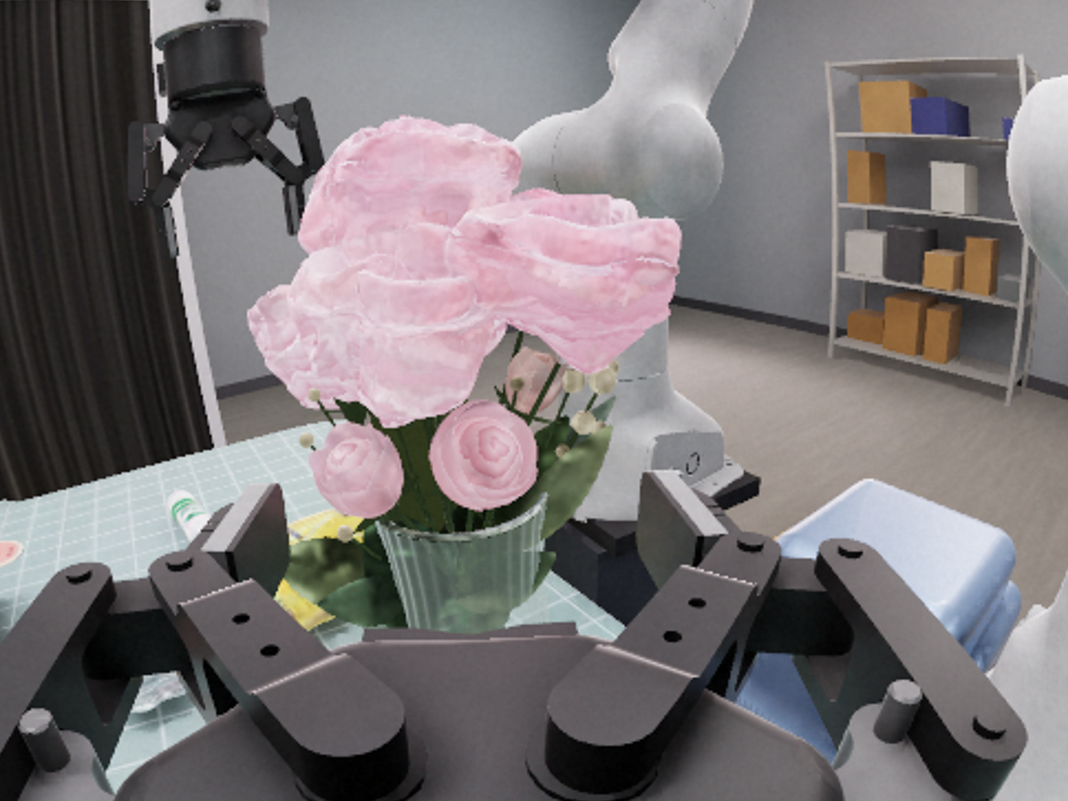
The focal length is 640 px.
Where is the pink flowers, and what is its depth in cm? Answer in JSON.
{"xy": [385, 345], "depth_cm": 14.6}
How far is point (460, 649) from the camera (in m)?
0.082
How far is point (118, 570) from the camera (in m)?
0.607
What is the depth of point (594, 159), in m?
0.471
